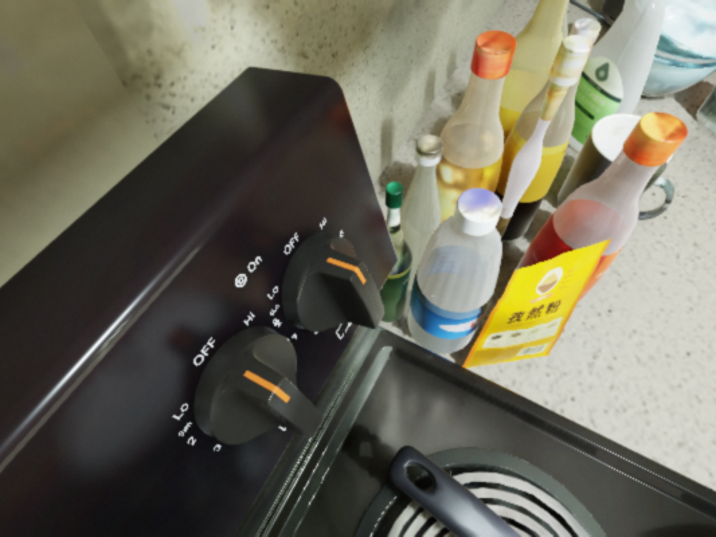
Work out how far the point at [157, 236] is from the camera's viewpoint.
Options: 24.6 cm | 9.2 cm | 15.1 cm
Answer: 15.1 cm
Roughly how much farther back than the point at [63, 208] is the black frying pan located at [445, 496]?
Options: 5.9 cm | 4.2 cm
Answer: 5.9 cm
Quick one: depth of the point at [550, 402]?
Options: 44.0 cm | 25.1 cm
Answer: 44.0 cm
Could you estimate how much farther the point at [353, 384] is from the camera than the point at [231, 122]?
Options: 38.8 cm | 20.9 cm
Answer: 20.9 cm
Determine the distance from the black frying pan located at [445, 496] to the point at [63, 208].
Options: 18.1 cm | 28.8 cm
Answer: 28.8 cm
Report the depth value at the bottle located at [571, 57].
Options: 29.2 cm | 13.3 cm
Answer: 29.2 cm
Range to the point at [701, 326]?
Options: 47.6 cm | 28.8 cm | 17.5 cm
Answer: 47.6 cm
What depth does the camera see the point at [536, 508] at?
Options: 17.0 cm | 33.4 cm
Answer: 33.4 cm
